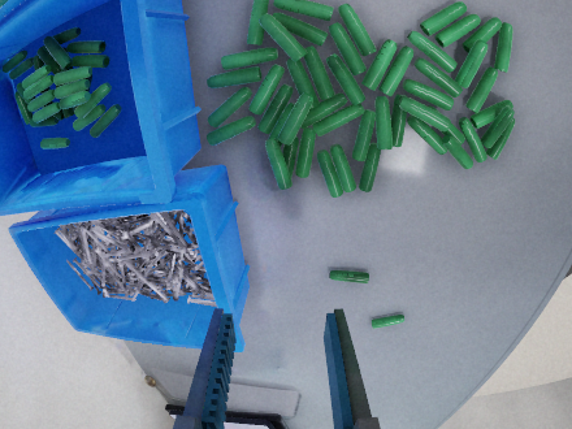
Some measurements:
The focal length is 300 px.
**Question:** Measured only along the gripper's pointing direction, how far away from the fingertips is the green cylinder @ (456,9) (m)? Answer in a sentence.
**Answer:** The forward offset of the green cylinder @ (456,9) from the gripper's fingertips along the approach axis is 0.037 metres.

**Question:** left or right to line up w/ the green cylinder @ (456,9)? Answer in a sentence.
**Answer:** To center on the green cylinder @ (456,9), the arm must translate right.

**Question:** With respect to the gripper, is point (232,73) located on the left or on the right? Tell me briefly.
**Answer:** Point (232,73) is positioned to the gripper's left.

